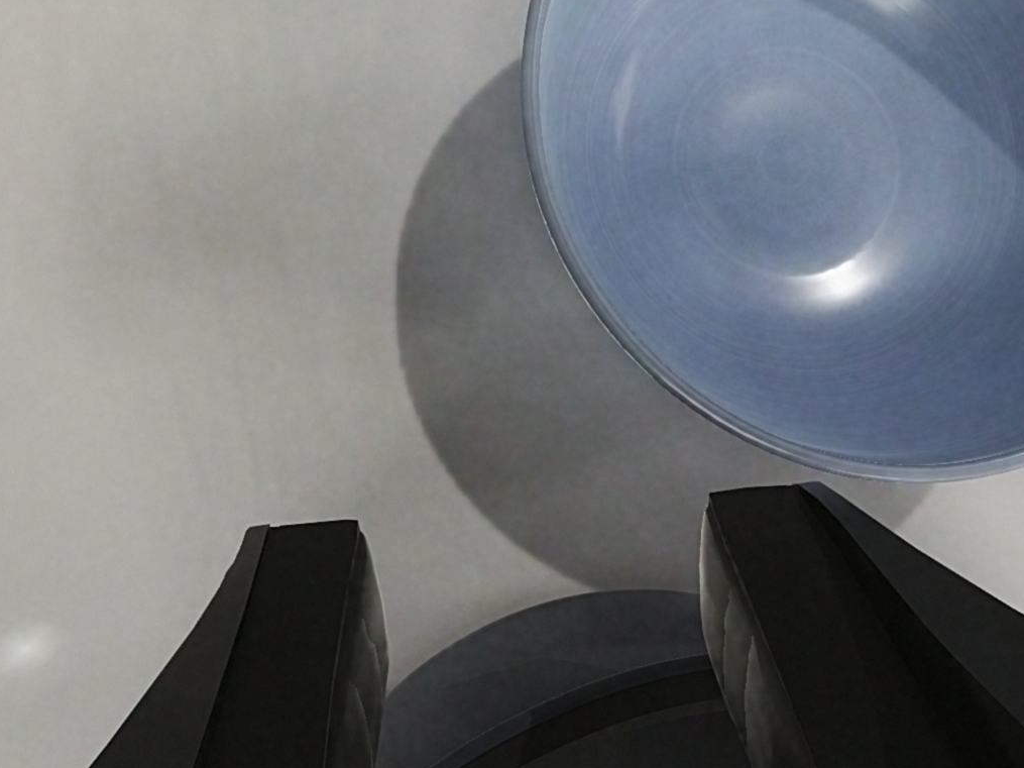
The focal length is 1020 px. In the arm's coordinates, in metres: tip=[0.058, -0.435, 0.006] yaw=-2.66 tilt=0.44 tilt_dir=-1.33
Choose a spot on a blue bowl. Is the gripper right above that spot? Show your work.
Blue bowl: pixel (932, 295)
Spot straight below the gripper: (477, 485)
Gap right in the image: about 0.102 m
Gap up in the image: about 0.033 m
Image right, in the arm's axes = (cos(yaw), sin(yaw)) = (cos(-2.66), sin(-2.66)) = (-0.886, -0.463)
Image up, in the arm's axes = (-sin(yaw), cos(yaw)) = (0.463, -0.886)
Move = gap right * image right + gap up * image up = 0.102 * (-0.886, -0.463) + 0.033 * (0.463, -0.886) = (-0.075, -0.076) m
Target = tip + move = (0.058, -0.435) + (-0.075, -0.076) = (-0.017, -0.511) m
Length of the move = sqrt((-0.075)^2 + (-0.076)^2) = 0.107 m
Lined up (within 0.02 m)? 0.107 >= 0.02, so no
